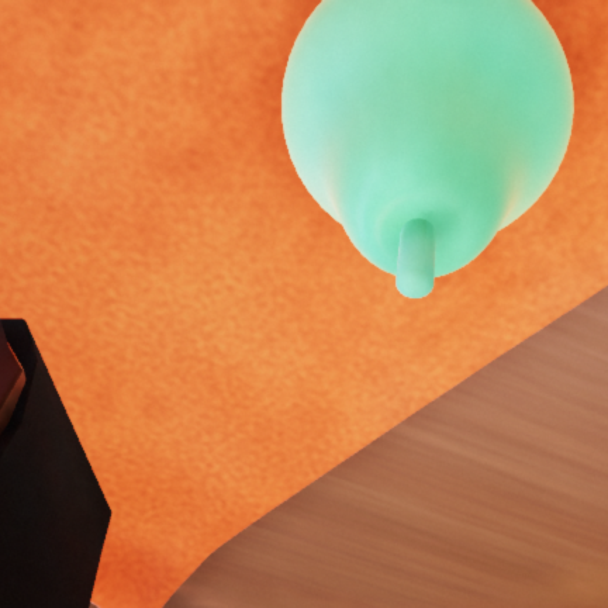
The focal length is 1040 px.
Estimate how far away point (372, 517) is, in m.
0.222
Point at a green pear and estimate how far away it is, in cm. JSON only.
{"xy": [379, 79], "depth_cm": 12.6}
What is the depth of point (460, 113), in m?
0.123
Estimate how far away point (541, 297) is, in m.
0.186
